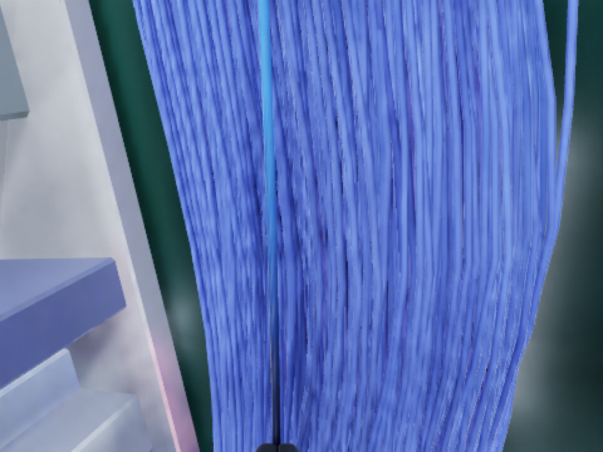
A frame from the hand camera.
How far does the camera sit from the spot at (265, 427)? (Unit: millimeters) Roughly 125 millimeters
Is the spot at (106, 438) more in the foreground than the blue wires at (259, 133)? No
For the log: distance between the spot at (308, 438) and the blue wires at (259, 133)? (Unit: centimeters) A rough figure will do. Roughly 7 centimeters
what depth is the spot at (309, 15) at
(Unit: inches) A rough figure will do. Roughly 4 inches
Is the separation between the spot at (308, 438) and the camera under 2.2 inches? No
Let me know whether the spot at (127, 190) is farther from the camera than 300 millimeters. No
